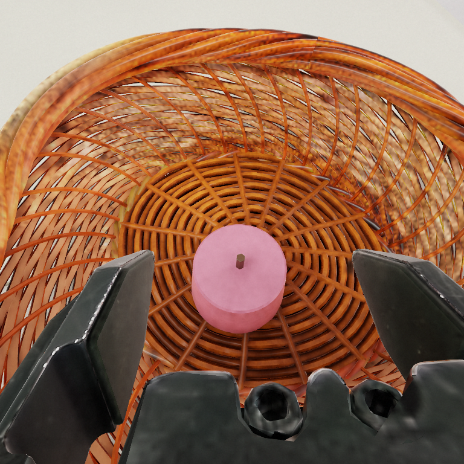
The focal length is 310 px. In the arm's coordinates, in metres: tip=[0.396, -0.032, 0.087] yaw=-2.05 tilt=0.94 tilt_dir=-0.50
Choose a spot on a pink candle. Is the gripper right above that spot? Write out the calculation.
Pink candle: at (224, 274)
Spot straight below the gripper: (244, 294)
Error right in the image ≈ -0.010 m
Error up in the image ≈ 0.010 m
Image right, in the arm's axes = (cos(yaw), sin(yaw)) = (cos(-2.05), sin(-2.05)) = (-0.461, -0.887)
Image up, in the arm's axes = (-sin(yaw), cos(yaw)) = (0.887, -0.461)
Move = error right × image right + error up × image up = -0.010 × (-0.461, -0.887) + 0.010 × (0.887, -0.461) = (0.013, 0.004) m
Target = tip + move = (0.396, -0.032) + (0.013, 0.004) = (0.409, -0.028) m
Length of the move = √(0.013² + 0.004²) = 0.014 m
Lined up (within 0.02 m)? 0.014 < 0.02, so yes
